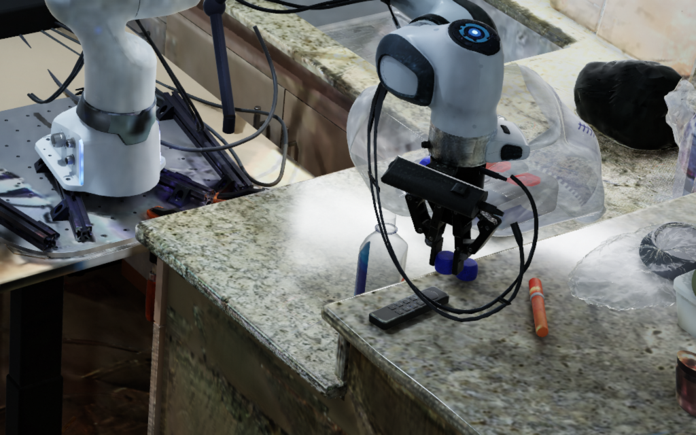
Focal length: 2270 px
What's the distance to the black remote control seen at 383,314 from the camera position? A rough figure will do. Tell me briefly.
The black remote control seen at 383,314 has a depth from the camera of 3.0 m.

how far apart point 327,69 and the black remote control seen at 383,314
A rough figure will do. Tell me briefly.
The 3D distance between point 327,69 and the black remote control seen at 383,314 comes to 1.0 m.

farther from camera: point 519,422 or point 121,164? Tell me briefly.
Between point 519,422 and point 121,164, the one lying at greater depth is point 121,164.

Point 573,96 closer than 9 m to the lens?
yep

